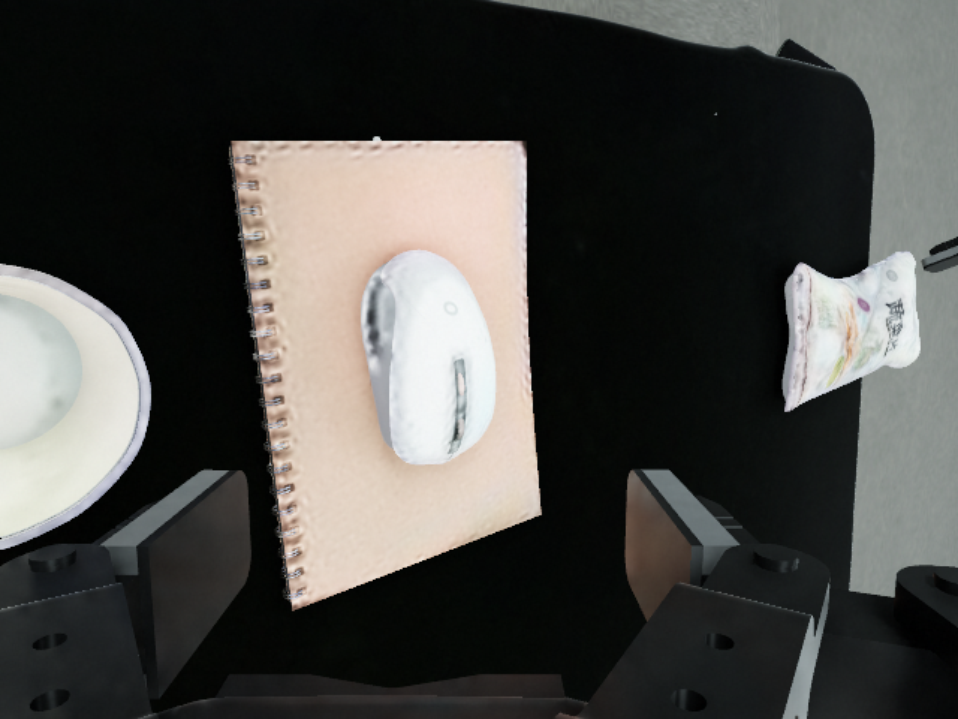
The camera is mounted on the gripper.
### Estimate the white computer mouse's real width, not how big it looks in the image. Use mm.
59 mm

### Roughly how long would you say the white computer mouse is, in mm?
99 mm

